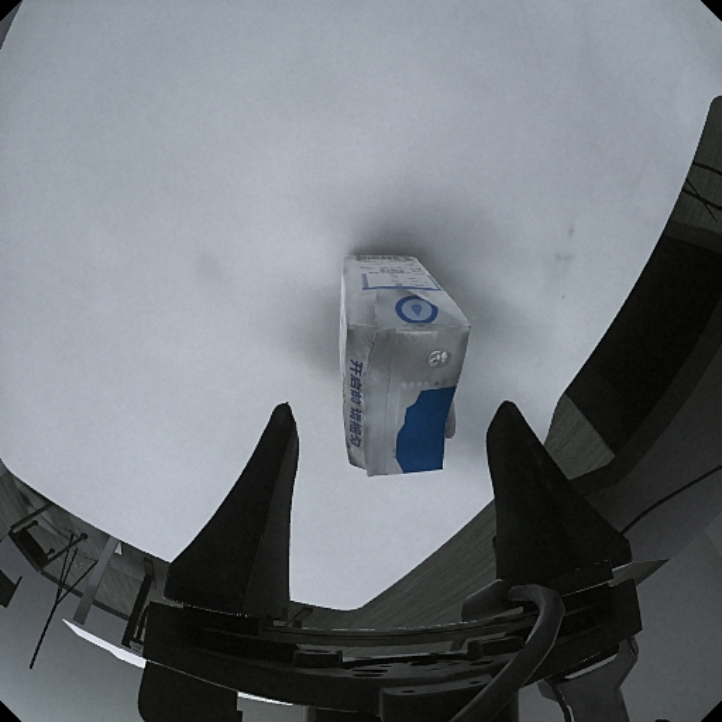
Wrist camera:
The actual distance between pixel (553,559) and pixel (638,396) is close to 48 cm.
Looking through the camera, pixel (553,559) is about 7 cm away.
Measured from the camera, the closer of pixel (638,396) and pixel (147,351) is pixel (147,351).
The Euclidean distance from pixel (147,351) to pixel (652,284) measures 68 cm.
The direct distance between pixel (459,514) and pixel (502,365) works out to 17 cm.
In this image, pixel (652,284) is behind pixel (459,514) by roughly 11 cm.
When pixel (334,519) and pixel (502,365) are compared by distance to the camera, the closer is pixel (502,365).
